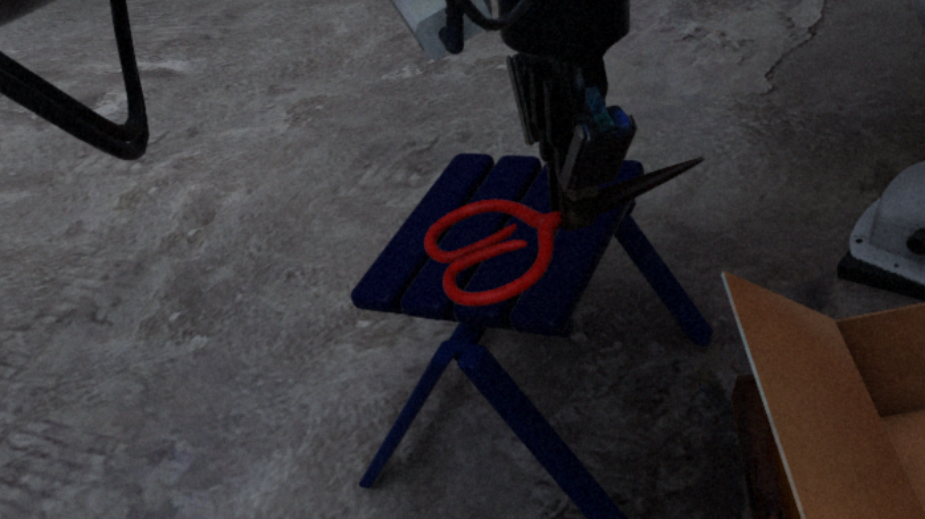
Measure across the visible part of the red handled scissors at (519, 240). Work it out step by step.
Real span: about 7.6 cm
Edges: (450, 264), (561, 227)
Span in pixels = sqrt((561 - 450)^2 + (264 - 227)^2) = 117 px
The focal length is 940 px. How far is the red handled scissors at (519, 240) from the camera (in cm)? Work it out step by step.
Distance from the camera = focal length * real span / span in pixels = 940 * 7.6 / 117 = 61.1 cm
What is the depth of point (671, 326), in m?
1.04
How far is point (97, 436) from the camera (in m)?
1.14
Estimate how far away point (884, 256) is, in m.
1.01
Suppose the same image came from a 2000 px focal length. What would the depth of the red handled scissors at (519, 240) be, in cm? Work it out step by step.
Distance from the camera = focal length * real span / span in pixels = 2000 * 7.6 / 117 = 129.9 cm
